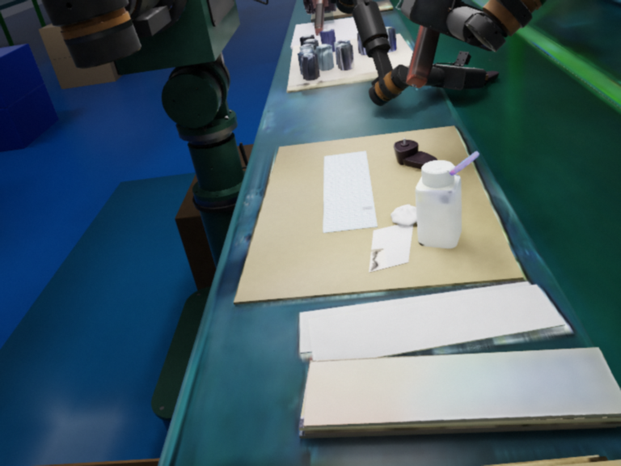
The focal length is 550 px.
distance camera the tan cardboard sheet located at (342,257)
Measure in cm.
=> About 81.0 cm from the camera.
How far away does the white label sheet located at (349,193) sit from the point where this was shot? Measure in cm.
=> Maybe 97.4 cm.
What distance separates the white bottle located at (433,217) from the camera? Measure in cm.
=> The depth is 76.8 cm.
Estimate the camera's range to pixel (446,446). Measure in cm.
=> It's 52.2 cm away.
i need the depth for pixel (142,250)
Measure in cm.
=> Somewhere near 244.7 cm.
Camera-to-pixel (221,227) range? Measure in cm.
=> I'd estimate 121.2 cm.
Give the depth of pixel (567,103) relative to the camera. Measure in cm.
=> Looks like 122.2 cm.
